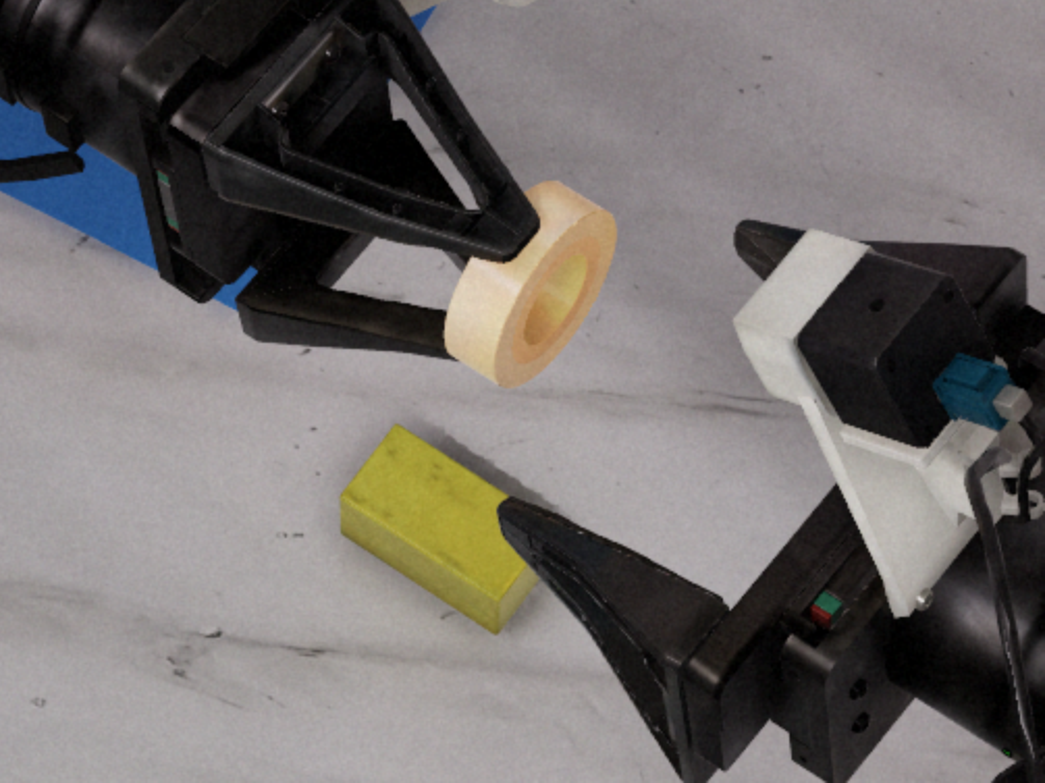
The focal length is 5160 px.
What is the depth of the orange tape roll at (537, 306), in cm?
129.0
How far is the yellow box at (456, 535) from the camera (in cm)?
153.1
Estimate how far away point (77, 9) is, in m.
1.313
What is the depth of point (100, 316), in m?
1.580
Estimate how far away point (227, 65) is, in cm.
127.2
